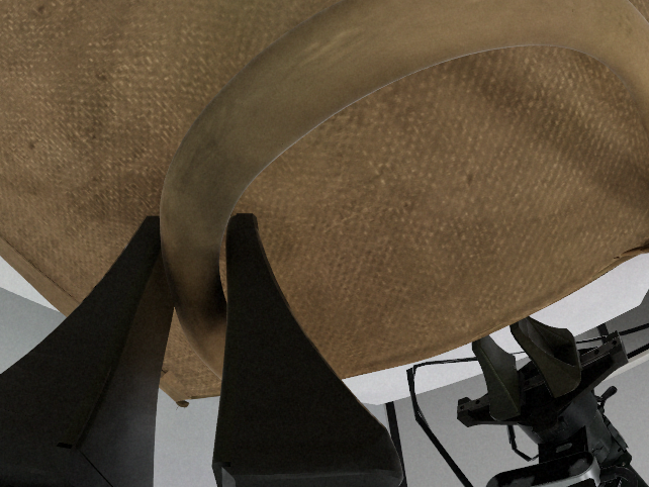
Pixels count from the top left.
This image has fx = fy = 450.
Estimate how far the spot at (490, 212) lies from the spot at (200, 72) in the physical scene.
The spot at (200, 72) and the spot at (490, 212) sit about 11.0 cm from each other.

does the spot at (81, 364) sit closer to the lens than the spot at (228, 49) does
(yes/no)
Yes.

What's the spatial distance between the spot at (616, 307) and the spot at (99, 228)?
From the spot at (616, 307) to the spot at (99, 228) it is 92.7 cm.

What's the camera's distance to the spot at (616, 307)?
The camera is separated from the spot at (616, 307) by 77.9 cm.

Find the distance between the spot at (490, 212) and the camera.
The camera is separated from the spot at (490, 212) by 14.9 cm.

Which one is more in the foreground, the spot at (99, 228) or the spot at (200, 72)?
The nearer to the camera, of the spot at (99, 228) and the spot at (200, 72), is the spot at (200, 72).

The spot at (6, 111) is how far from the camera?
From where the picture was taken, the spot at (6, 111) is about 13.8 cm away.

